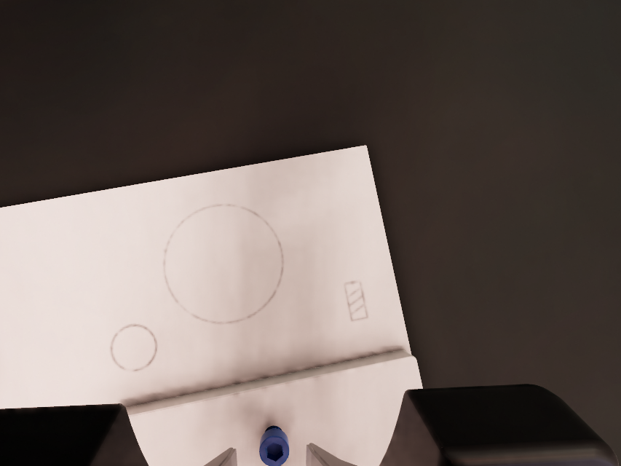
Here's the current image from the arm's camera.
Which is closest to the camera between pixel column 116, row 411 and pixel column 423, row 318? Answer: Pixel column 116, row 411.
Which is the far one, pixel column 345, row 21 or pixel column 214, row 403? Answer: Pixel column 345, row 21.
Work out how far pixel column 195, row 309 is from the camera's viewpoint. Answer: Around 185 mm.
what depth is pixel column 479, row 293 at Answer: Around 209 mm.
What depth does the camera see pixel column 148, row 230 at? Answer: Around 187 mm.
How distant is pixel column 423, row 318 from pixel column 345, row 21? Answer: Around 177 mm.
